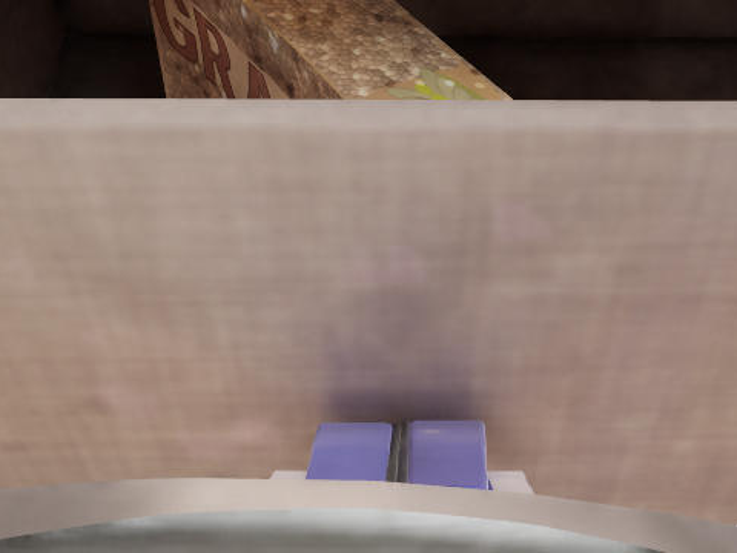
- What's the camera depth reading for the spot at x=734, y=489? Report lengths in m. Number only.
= 0.179
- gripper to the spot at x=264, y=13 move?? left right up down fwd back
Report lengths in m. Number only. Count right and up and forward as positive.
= [-0.034, 0.079, 0.102]
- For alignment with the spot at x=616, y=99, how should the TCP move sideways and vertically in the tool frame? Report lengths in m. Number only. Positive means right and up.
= [0.077, 0.065]
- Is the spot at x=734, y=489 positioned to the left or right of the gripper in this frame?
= right
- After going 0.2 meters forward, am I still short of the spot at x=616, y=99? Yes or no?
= yes
